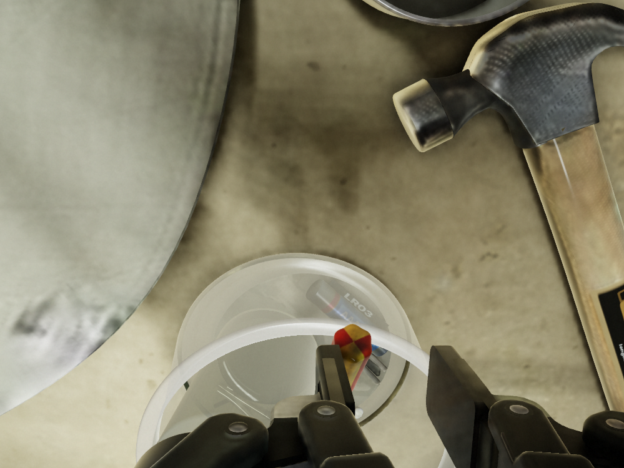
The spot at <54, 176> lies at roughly 16.1 cm from the camera.
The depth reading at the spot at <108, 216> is 17.0 cm.
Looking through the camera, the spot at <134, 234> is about 17.4 cm away.
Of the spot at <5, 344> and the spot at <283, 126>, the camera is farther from the spot at <283, 126>.
